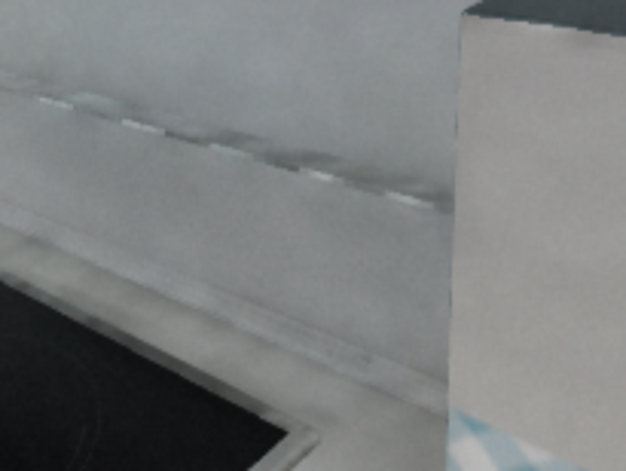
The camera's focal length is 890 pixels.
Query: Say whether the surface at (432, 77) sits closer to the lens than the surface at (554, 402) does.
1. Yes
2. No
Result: 2. No
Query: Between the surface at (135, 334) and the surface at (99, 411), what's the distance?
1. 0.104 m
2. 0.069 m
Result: 2. 0.069 m
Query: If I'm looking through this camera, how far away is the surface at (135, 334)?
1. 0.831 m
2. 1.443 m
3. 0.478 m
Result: 3. 0.478 m
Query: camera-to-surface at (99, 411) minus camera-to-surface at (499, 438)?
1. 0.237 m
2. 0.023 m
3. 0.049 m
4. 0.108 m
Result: 1. 0.237 m
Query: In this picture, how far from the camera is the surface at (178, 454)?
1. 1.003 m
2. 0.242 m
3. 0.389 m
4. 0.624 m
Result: 3. 0.389 m
